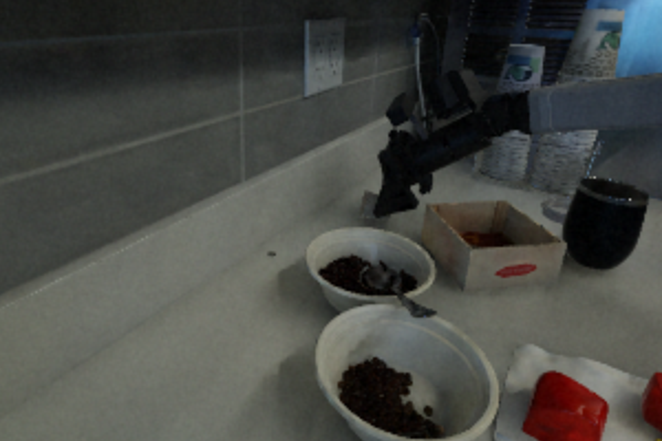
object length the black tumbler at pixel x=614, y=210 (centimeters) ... 13.1
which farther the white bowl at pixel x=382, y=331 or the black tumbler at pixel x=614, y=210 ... black tumbler
